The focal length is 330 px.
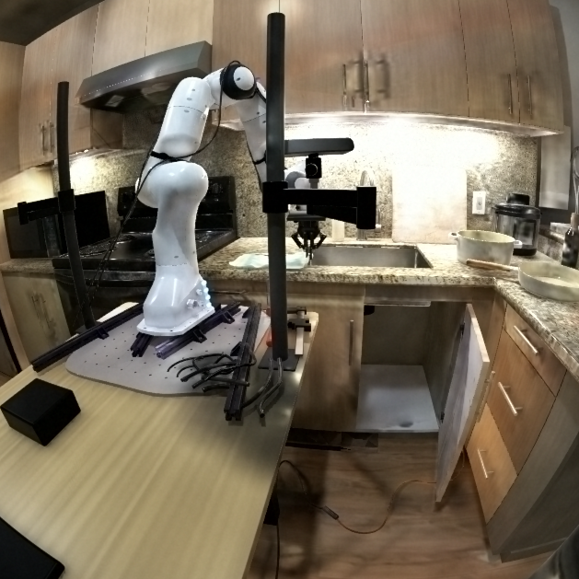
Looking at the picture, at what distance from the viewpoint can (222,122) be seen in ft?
4.226

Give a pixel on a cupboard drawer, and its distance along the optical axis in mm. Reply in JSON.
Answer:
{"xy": [486, 448], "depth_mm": 953}

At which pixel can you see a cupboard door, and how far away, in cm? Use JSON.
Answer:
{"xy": [334, 36], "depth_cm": 105.6}

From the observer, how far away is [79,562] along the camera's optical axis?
23.7 centimetres

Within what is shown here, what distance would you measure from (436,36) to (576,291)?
1112 mm

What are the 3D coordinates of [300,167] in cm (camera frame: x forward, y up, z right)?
(103.8, 40.3, 3.4)

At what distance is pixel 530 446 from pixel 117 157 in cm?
241.4

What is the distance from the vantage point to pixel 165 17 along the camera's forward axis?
1139 millimetres

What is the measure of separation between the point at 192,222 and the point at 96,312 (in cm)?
89.4

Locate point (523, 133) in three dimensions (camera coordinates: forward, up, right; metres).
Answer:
(1.257, 0.806, 1.211)

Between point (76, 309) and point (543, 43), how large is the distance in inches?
98.03

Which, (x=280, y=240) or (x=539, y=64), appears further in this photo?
(x=539, y=64)

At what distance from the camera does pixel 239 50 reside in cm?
115.1

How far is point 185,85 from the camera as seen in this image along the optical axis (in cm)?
68.5

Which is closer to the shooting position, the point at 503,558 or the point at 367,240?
the point at 503,558

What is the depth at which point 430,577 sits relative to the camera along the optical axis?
0.734 meters

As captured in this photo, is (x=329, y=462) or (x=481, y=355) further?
(x=329, y=462)

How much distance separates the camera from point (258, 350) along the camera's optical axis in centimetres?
74.4

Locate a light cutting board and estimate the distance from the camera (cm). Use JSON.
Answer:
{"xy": [427, 200], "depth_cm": 143.9}

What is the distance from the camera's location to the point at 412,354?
1823mm
